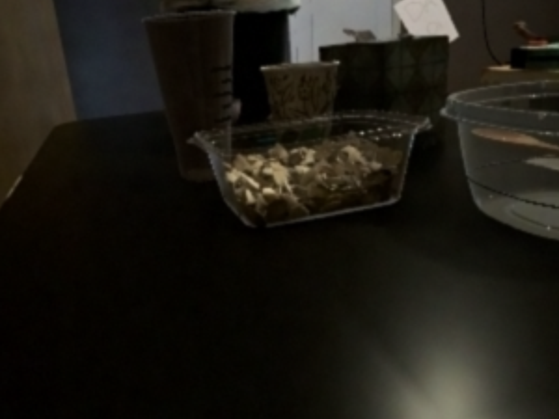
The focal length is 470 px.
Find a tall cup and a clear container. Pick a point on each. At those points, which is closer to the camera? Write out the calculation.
Tall cup: at (194, 62), depth: about 46.9 cm
Clear container: at (291, 185), depth: about 36.5 cm
Depths: 36.5 < 46.9
Answer: clear container
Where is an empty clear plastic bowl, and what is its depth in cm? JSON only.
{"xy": [543, 133], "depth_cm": 27.6}
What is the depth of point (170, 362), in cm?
22.8
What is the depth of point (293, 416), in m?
0.189
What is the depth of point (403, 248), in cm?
32.5
